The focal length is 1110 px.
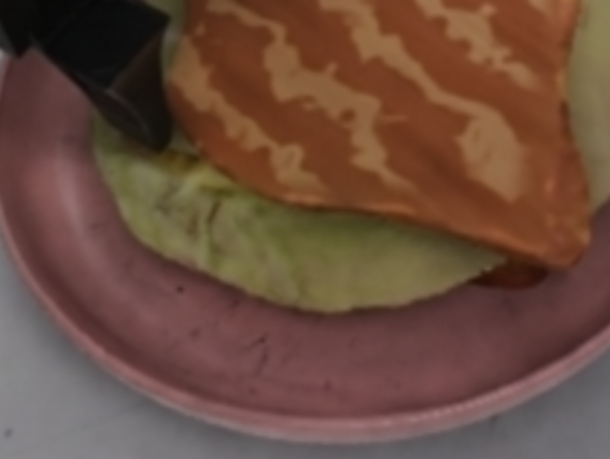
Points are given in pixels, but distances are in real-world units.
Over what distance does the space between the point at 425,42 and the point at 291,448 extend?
0.12 metres

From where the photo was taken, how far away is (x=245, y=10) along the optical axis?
1.105 ft

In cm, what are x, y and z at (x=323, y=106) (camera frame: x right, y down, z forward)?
(0.5, -3.5, 31.6)

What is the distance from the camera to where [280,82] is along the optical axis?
32.1cm

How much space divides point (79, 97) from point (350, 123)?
0.319 ft

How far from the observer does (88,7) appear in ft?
0.82

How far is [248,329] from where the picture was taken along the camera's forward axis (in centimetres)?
31.2

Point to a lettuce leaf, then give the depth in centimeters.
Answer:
(172, 219), 31.1 centimeters

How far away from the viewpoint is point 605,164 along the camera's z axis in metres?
0.30

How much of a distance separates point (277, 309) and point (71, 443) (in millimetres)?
68

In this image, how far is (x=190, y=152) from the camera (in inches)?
12.57

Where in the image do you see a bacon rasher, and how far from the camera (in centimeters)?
(297,68), 32.4 centimeters

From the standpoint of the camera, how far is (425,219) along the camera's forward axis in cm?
29.2

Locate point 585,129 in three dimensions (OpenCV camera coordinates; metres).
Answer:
(0.076, -0.028, 0.307)

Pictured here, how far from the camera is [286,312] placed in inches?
12.37

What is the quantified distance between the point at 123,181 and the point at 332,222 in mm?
62
